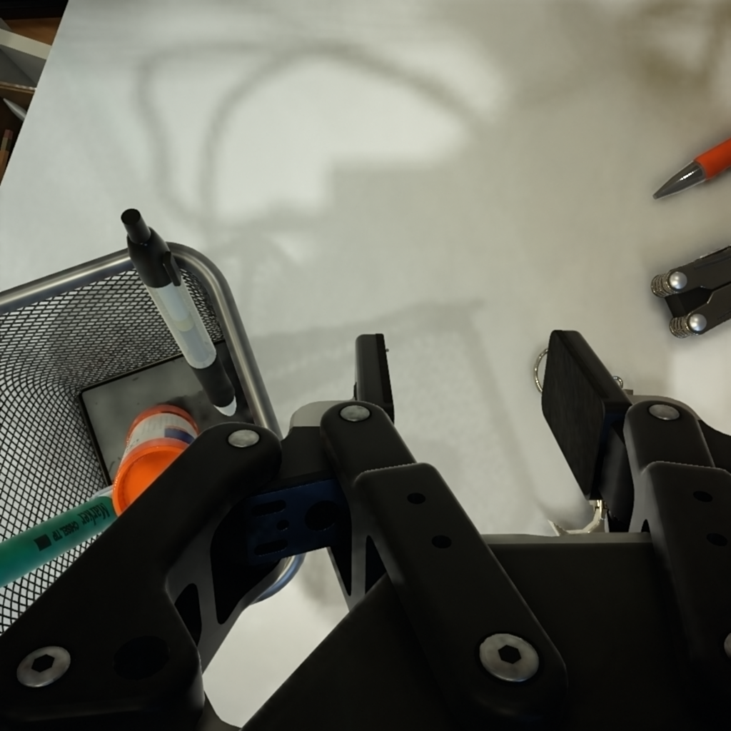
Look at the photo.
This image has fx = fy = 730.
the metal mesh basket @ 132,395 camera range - 30 cm
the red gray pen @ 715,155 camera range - 30 cm
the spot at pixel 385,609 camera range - 9 cm
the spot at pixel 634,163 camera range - 31 cm
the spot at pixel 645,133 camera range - 31 cm
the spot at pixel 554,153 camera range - 31 cm
